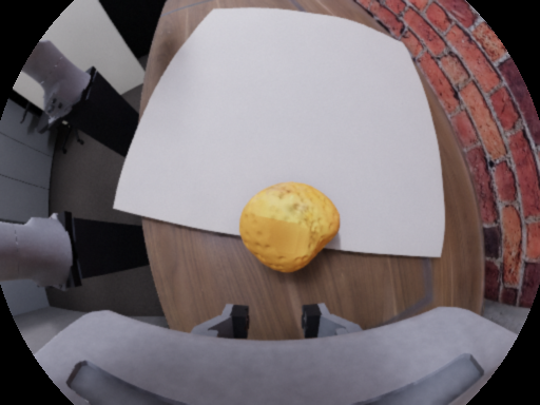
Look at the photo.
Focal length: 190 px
nearer the camera, point 255,21 or point 410,255	point 410,255
the flat white sheet near 324,103 or point 232,0 in front	flat white sheet near 324,103
range to point 327,74 (centimetres)	31.7
camera-to-point 74,109 distance (centimetres)	32.0
3D distance between the flat white sheet near 324,103 and point 410,255 (centimetres)	30.6
